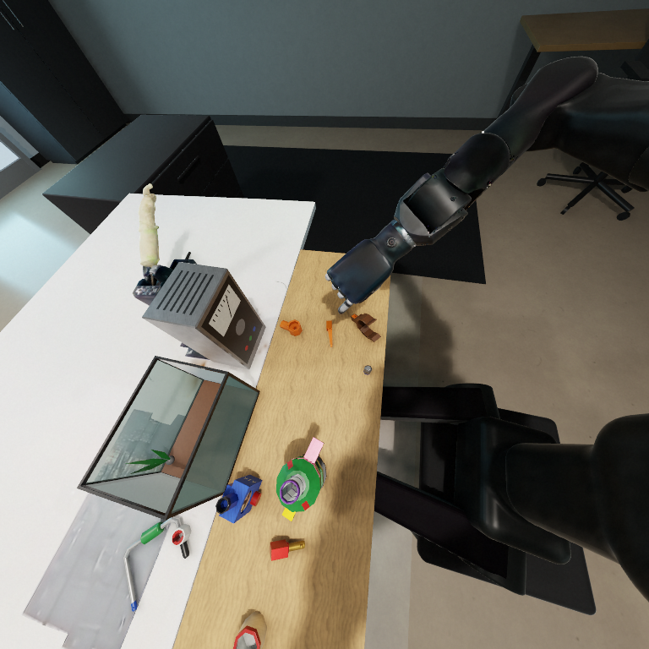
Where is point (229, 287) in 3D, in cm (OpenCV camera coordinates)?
(-17.0, -6.6, 40.1)

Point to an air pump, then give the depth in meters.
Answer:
(231, 501), 0.340 meters

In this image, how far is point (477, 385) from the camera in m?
0.637

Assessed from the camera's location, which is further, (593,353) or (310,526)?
(593,353)

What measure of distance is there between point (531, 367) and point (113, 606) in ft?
5.597

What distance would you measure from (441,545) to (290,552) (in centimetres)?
35.7

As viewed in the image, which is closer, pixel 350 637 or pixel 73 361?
pixel 350 637

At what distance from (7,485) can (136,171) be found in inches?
50.81

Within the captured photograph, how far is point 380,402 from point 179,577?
45.5 centimetres

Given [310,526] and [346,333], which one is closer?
[310,526]

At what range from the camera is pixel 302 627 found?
0.339m

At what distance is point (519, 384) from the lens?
1177 millimetres

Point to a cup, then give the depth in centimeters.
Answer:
[252, 631], 31.6 centimeters

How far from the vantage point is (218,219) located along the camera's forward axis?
2.638ft

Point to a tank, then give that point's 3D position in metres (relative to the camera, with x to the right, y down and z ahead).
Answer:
(172, 442), at (-0.311, 0.242, 0.460)

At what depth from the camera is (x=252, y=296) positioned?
0.634m

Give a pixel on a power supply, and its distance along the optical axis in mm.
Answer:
(211, 293), 363 mm

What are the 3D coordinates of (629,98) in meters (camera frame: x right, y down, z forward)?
(0.347, -0.257, 0.255)

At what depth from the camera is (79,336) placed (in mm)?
613

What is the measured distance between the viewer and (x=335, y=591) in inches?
13.93

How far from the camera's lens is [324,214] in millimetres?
1910
